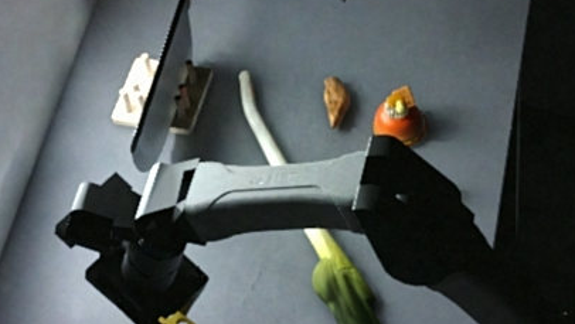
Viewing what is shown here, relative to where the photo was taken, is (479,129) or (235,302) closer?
(235,302)

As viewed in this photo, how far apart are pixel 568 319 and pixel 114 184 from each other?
499 mm

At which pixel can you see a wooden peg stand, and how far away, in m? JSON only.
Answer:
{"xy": [181, 116], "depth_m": 2.078}

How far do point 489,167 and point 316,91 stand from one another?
257 mm

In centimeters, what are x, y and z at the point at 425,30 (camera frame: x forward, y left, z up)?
(215.2, -18.3, 17.5)

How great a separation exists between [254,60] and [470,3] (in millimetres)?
301

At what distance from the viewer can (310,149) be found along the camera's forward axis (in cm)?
204.4

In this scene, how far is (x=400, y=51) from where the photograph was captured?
2133 mm

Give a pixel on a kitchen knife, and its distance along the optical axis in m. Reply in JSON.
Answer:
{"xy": [143, 153], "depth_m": 1.939}

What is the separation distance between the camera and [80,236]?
1636 millimetres

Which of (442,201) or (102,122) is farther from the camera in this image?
(102,122)

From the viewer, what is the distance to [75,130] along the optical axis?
6.900ft

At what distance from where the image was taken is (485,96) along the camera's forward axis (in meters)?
2.069

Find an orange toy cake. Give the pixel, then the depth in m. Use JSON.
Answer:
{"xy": [407, 116], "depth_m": 2.009}

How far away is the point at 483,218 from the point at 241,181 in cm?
49.2

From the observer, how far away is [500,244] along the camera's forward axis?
2839 mm

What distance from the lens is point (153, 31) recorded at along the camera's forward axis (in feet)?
7.222

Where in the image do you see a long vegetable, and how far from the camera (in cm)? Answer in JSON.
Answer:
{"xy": [336, 278], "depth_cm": 188.5}

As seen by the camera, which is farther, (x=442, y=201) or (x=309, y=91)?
(x=309, y=91)

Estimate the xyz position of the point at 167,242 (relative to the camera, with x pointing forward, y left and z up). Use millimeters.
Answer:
(1587, 117, -79)

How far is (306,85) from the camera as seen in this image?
2.112m
